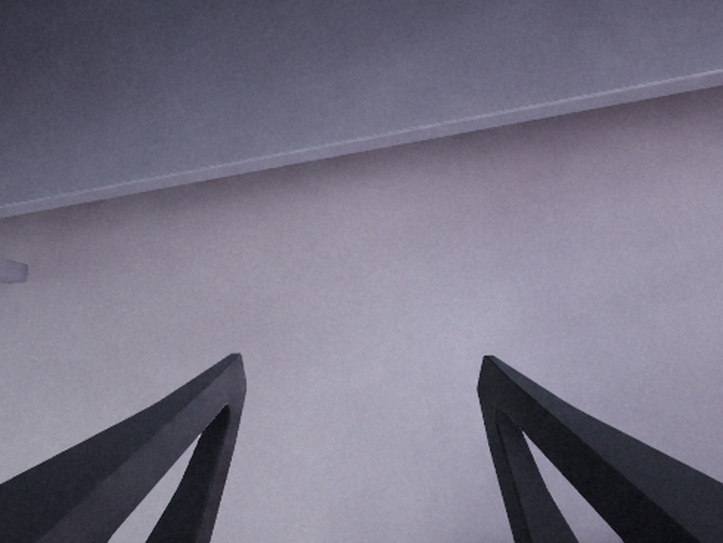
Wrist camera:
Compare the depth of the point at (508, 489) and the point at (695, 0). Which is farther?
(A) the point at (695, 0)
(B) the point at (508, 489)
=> A
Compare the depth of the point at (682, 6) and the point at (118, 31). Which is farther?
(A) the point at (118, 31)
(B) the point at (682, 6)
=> A
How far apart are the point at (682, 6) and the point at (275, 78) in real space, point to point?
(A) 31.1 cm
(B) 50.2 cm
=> B
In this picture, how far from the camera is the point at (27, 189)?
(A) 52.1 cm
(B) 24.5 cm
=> A
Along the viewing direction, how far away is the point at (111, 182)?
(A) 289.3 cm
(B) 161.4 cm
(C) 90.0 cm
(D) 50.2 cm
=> D
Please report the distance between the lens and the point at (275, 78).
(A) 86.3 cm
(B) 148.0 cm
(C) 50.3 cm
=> C
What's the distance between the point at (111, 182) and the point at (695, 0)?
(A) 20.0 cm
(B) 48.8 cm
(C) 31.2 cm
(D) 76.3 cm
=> D
